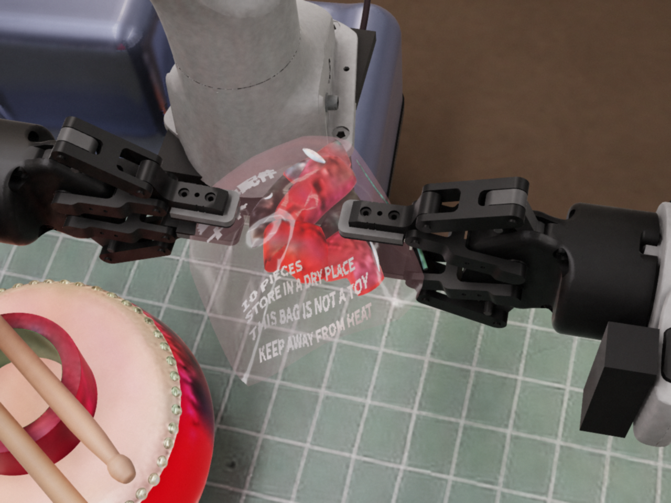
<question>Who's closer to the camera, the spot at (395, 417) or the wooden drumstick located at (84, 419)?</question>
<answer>wooden drumstick located at (84, 419)</answer>
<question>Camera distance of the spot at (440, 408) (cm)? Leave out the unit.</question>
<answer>86.4</answer>
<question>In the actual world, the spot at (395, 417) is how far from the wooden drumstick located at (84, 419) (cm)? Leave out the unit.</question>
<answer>28.4</answer>
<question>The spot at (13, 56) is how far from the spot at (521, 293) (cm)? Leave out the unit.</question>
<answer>70.7</answer>
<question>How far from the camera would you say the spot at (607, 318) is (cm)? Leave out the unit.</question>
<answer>56.0</answer>
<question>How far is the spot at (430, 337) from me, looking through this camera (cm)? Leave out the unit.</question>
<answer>89.6</answer>
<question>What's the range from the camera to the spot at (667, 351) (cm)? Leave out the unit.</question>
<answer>52.7</answer>
